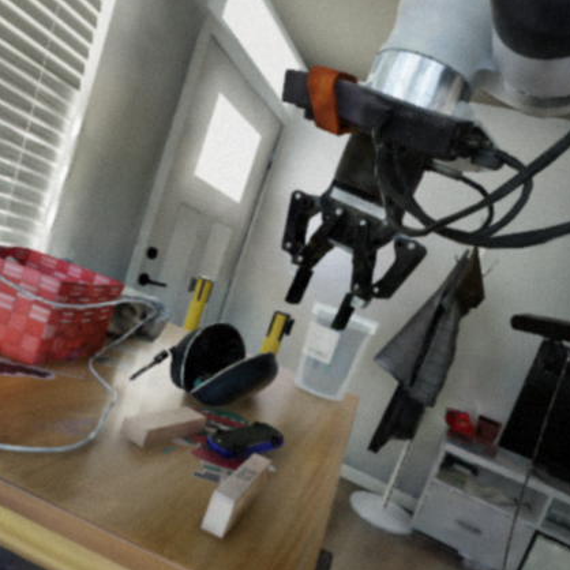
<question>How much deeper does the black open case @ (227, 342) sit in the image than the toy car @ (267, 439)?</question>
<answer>0.231 m</answer>
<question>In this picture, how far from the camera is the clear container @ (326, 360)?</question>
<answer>0.676 m</answer>
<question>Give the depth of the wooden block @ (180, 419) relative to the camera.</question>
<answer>0.365 m</answer>
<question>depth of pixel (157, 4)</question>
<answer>1.952 m</answer>
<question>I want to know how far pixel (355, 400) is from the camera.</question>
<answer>0.746 m</answer>
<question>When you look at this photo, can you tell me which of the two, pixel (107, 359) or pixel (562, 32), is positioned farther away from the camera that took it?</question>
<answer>Pixel (107, 359)</answer>
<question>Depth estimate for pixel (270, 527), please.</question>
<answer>0.271 m</answer>
